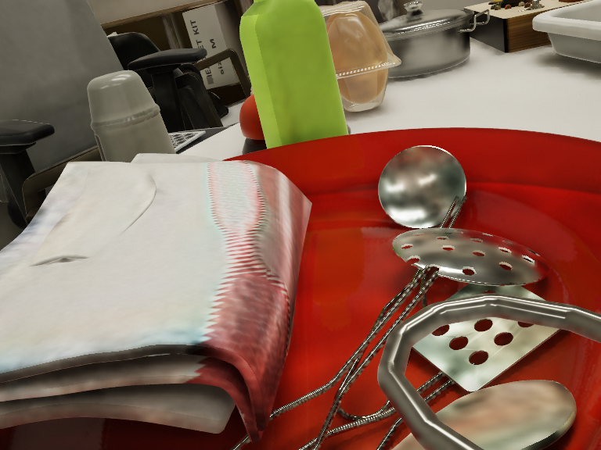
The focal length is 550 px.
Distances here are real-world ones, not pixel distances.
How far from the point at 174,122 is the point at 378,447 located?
1607 mm

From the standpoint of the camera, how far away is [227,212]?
17.8 cm

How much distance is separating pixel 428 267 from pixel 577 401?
0.048m

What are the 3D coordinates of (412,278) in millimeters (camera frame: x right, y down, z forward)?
(36, 17, 177)

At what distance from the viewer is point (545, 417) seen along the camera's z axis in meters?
0.108

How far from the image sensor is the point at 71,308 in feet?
0.385

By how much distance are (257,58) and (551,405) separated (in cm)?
21.0

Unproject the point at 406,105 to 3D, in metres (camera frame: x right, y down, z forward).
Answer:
(0.075, -0.084, 0.386)

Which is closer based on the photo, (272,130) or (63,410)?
(63,410)

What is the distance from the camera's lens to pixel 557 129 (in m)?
0.281

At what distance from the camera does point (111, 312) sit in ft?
0.369

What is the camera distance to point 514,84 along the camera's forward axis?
376mm

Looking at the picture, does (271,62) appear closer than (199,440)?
No

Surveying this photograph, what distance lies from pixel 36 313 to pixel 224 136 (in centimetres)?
31.4

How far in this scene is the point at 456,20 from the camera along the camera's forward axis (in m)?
0.444

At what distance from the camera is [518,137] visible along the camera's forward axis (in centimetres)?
21.7

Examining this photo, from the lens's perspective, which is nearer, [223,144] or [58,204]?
[58,204]

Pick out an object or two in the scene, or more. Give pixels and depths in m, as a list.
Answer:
- steel ladle (406, 198): 0.217 m
- steel slotted spoon (446, 260): 0.152 m
- small steel pot (440, 47): 0.452 m
- steel turner (435, 350): 0.137 m
- folded napkin (97, 280): 0.131 m
